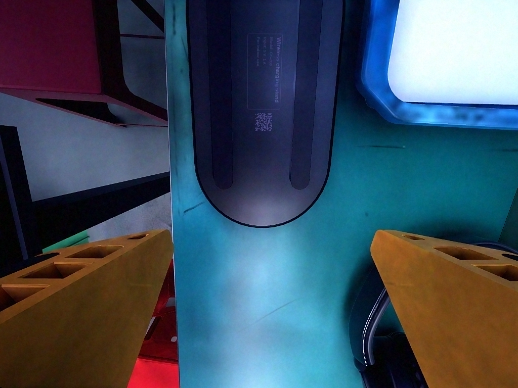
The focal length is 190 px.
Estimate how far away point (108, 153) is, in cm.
89.6
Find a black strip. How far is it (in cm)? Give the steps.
Position in the image: (222, 159)
Edge pixels: (210, 94), (231, 94)
Apparent size = 231 - 210 = 21 px
Physical size: about 1.3 cm
Depth = focal length * physical size / apparent size = 190 * 1.3 / 21 = 11.8 cm
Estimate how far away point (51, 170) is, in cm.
91.4
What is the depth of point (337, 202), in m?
0.17
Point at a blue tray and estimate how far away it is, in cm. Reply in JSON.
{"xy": [394, 111], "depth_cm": 12.1}
